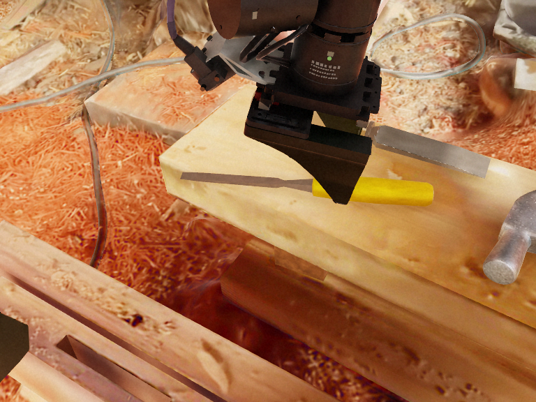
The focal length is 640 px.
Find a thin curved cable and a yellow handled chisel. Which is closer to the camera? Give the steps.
Thin curved cable: at (101, 202), depth ≈ 97.5 cm
Yellow handled chisel: at (405, 192), depth ≈ 59.3 cm
Compare the depths: 59.3 < 97.5
Answer: yellow handled chisel
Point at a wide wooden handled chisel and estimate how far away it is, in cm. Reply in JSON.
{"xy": [477, 164], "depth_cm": 63.1}
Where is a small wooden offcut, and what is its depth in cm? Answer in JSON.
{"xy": [47, 56], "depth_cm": 128.2}
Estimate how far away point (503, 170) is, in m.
0.635
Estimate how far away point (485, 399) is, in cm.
62.3
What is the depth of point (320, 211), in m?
0.605
